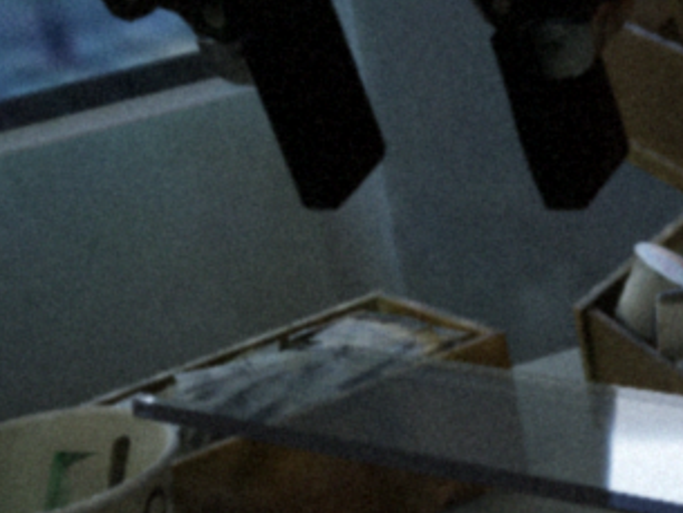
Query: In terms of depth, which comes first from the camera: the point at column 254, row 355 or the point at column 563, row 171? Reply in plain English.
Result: Looking at the point at column 254, row 355 and the point at column 563, row 171, the camera sits closer to the point at column 563, row 171.
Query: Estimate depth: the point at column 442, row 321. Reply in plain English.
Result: The camera is separated from the point at column 442, row 321 by 101.8 cm.
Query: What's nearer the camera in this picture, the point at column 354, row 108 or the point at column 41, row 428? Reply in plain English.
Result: Looking at the point at column 354, row 108 and the point at column 41, row 428, the camera sits closer to the point at column 354, row 108.
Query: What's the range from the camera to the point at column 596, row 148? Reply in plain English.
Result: The point at column 596, row 148 lies at roughly 46.7 cm from the camera.
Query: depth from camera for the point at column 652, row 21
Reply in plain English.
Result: The point at column 652, row 21 lies at roughly 93.3 cm from the camera.
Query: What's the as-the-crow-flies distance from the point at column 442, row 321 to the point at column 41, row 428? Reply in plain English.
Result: The distance from the point at column 442, row 321 to the point at column 41, row 428 is 22.9 cm.
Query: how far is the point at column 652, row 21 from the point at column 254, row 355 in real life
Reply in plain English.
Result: The segment joining the point at column 254, row 355 and the point at column 652, row 21 has a length of 20.9 cm.
